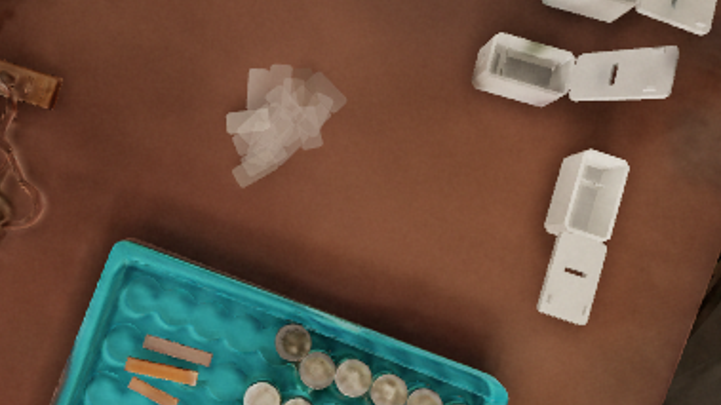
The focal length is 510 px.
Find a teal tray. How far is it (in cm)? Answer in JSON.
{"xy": [143, 274], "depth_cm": 16.2}
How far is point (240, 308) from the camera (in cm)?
16.1
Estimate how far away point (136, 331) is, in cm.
16.2
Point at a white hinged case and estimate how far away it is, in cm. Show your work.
Position in the image: (604, 175)
Edges: (554, 315), (599, 152)
Apparent span = sqrt((599 - 554)^2 + (315 - 152)^2) = 169 px
Actual span: about 5.4 cm
Distance from the camera = focal length * actual span / apparent span = 510 * 5.4 / 169 = 16.3 cm
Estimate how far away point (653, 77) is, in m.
0.147
